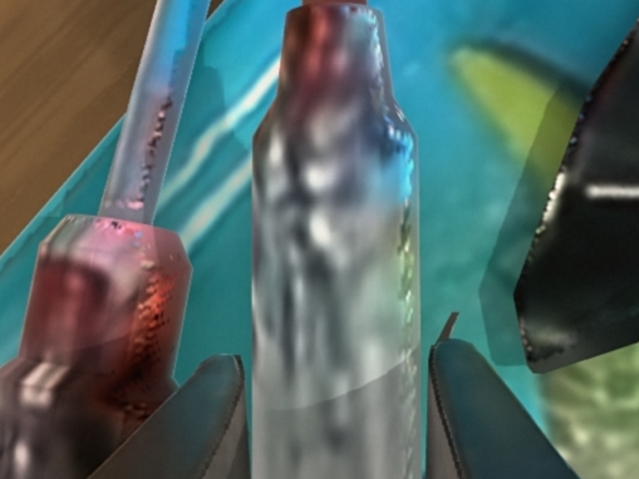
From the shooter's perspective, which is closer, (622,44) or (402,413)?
(402,413)

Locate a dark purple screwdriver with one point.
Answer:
(74, 373)

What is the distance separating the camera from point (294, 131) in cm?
9.4

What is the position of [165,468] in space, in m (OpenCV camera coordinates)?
(-0.011, 0.016, 0.073)

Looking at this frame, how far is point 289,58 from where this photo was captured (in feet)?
0.32

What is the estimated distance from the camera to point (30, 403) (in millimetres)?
115

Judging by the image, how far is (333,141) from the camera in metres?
0.09

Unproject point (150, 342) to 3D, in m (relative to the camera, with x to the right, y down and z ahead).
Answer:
(-0.020, 0.012, 0.120)

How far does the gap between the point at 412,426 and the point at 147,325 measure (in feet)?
0.13

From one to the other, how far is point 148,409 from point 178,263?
0.02 meters

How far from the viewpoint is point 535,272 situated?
0.400 feet

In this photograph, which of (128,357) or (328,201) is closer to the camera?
(328,201)

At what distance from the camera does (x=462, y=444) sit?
0.240 ft

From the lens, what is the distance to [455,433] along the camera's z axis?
7.5 centimetres

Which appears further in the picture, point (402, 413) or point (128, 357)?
point (128, 357)

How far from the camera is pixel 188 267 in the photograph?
4.96 inches

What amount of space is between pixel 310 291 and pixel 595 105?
0.05 meters

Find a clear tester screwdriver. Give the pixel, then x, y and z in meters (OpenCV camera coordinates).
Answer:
[357,216], at (0.004, -0.002, 0.092)
